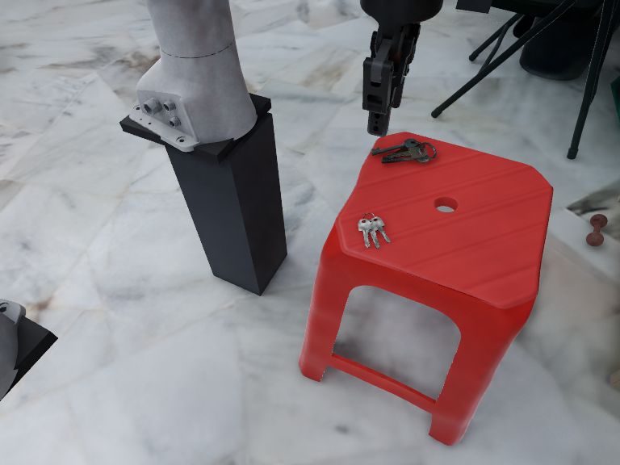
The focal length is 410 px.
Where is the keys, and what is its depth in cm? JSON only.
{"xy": [411, 148], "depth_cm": 64.7}
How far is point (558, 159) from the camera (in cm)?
129.7
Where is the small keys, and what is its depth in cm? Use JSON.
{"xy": [368, 227], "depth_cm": 55.8}
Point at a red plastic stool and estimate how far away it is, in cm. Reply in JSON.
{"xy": [490, 214], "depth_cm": 57.4}
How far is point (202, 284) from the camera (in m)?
1.033
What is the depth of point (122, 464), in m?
0.785
